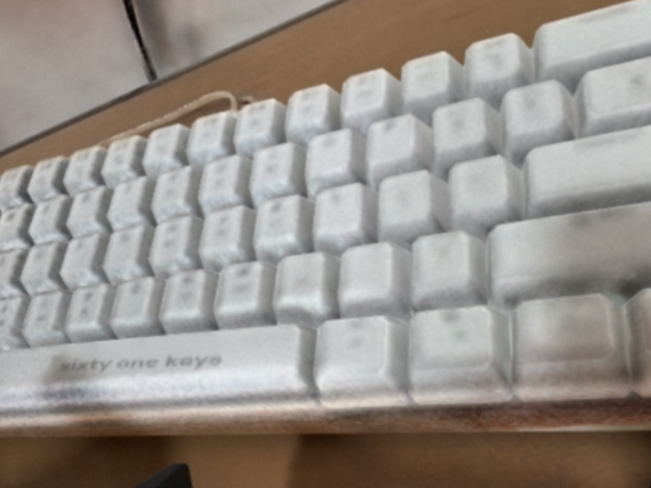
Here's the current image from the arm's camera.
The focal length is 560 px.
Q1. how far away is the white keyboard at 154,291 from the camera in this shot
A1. 0.172 m

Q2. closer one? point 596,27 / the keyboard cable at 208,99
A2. point 596,27

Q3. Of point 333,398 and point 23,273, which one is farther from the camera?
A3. point 23,273

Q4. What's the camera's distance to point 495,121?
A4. 0.146 m

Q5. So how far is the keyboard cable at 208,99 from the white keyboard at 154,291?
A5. 0.117 m

